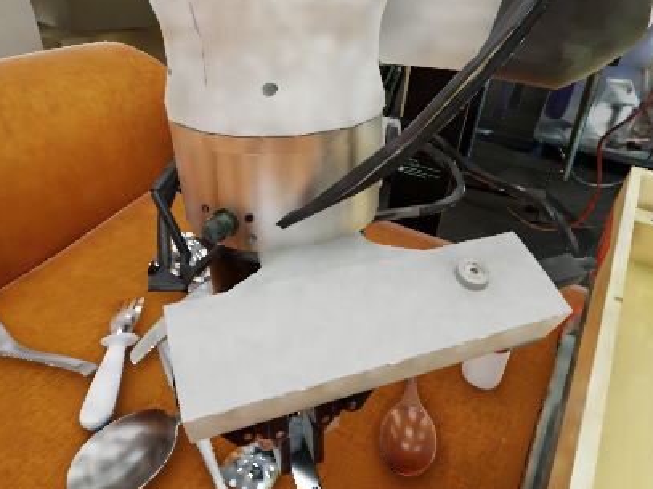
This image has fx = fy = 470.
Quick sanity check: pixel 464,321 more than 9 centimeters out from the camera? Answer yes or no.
yes
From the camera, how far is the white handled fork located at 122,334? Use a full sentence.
The white handled fork located at 122,334 is at a depth of 41.5 centimeters.
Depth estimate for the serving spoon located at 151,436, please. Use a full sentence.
The depth of the serving spoon located at 151,436 is 35.1 centimeters.
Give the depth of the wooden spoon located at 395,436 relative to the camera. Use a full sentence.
Seen from the camera, the wooden spoon located at 395,436 lies at a depth of 36.2 centimeters.
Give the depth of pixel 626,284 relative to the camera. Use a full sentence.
Pixel 626,284 sits 33.5 centimeters from the camera.
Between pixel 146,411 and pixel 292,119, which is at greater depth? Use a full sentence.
Comparing how far pixel 146,411 and pixel 292,119 are from the camera, the farther is pixel 146,411.
